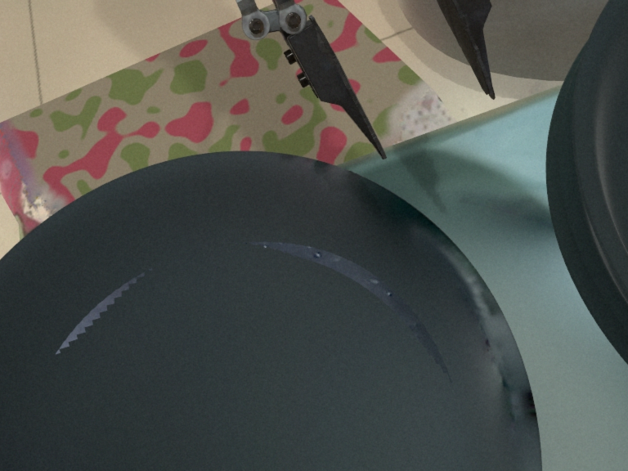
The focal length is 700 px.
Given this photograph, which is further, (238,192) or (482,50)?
(238,192)

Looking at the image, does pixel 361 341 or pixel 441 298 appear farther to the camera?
pixel 361 341

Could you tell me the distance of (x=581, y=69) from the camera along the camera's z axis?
330 mm

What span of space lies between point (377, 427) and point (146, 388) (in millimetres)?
147

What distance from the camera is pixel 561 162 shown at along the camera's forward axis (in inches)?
13.63

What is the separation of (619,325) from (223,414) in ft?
0.743

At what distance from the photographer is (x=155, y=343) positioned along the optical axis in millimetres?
440

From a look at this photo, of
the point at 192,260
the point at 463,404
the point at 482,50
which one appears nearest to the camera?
the point at 482,50

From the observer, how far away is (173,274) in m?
0.444

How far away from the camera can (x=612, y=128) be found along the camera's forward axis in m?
0.365

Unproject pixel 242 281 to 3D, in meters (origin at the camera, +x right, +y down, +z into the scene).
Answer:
(-0.045, 0.029, 0.439)

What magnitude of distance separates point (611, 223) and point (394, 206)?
104 millimetres

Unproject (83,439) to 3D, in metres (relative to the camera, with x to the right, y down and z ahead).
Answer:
(-0.140, 0.124, 0.421)

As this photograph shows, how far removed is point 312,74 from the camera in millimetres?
257

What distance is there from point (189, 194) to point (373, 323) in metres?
0.132

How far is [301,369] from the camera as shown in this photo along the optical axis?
1.367 ft

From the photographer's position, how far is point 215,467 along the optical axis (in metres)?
0.402
